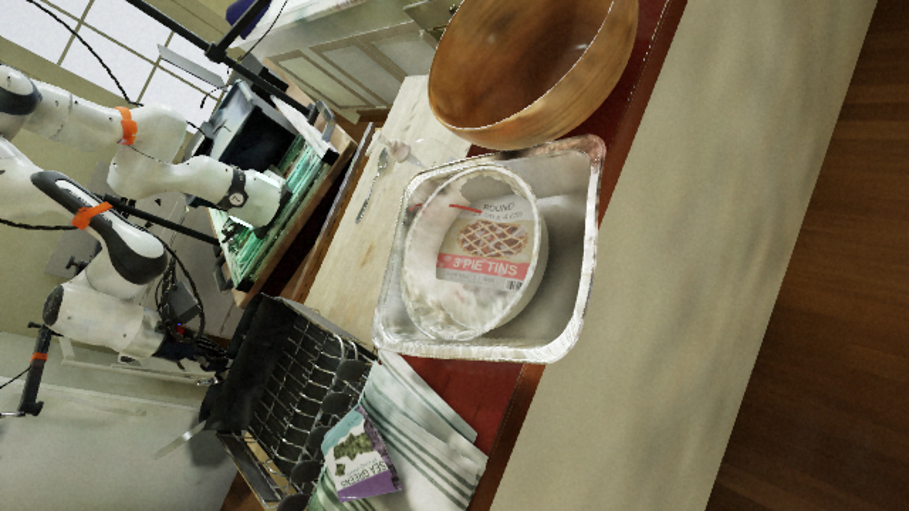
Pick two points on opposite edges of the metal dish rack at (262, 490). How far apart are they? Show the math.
Real size ≈ 34.0 cm
Edge pixels: (253, 490), (328, 320)
Size in pixels = √((328 − 253)² + (490 − 320)²) = 186 px
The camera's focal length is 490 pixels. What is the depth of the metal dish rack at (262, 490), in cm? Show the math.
Depth = focal length × real size / size in pixels = 490 × 34.0 / 186 = 89.6 cm
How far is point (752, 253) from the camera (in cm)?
116.2
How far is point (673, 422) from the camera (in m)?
1.040
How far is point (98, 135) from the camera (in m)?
1.099
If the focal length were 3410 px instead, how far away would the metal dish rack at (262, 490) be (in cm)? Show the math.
Depth = focal length × real size / size in pixels = 3410 × 34.0 / 186 = 623.3 cm
